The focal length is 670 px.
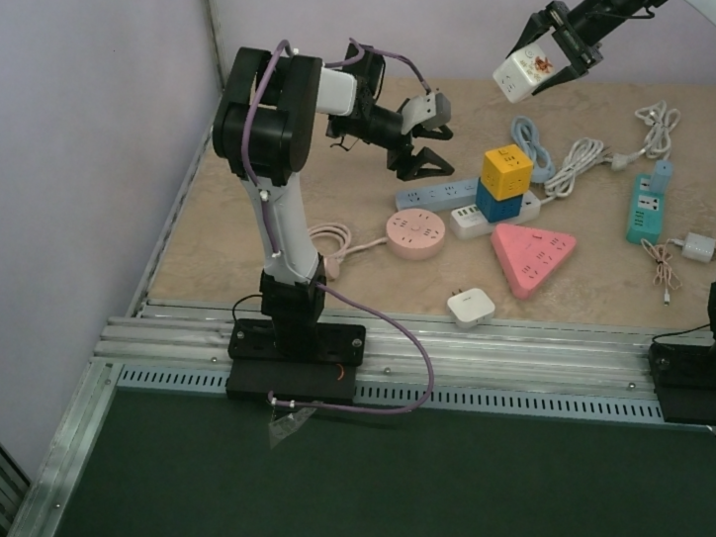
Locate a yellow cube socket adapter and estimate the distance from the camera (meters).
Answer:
(498, 177), 1.069 meters

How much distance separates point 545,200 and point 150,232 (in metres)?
0.723

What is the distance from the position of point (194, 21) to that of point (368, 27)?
37.3 cm

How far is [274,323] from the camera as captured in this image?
3.083 feet

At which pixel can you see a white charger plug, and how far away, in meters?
(477, 302), 1.047 meters

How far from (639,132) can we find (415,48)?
20.04 inches

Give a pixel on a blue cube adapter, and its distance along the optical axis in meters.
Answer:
(483, 202), 1.148 meters

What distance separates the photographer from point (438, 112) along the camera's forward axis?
964mm

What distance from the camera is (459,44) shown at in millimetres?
1479

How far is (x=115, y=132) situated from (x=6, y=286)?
1.163ft

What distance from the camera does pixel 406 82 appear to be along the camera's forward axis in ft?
5.009

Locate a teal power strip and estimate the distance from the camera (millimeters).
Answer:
[648, 209], 1165 millimeters

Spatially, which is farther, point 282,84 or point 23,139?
point 23,139

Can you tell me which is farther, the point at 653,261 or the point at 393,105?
the point at 393,105

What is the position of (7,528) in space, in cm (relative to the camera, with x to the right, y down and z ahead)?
(-44.2, 32.8, 83.9)

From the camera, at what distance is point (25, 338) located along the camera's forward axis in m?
0.841

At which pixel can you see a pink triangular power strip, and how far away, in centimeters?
(526, 259), 108.0 centimeters

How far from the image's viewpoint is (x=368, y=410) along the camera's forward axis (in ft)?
2.933

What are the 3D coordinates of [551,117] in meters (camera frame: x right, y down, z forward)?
(0.409, -0.320, 1.417)

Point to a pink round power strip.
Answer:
[410,228]

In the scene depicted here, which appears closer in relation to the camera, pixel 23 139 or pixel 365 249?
pixel 23 139

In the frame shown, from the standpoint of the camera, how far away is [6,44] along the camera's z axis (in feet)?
2.521

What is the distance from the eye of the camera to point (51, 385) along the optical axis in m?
0.911
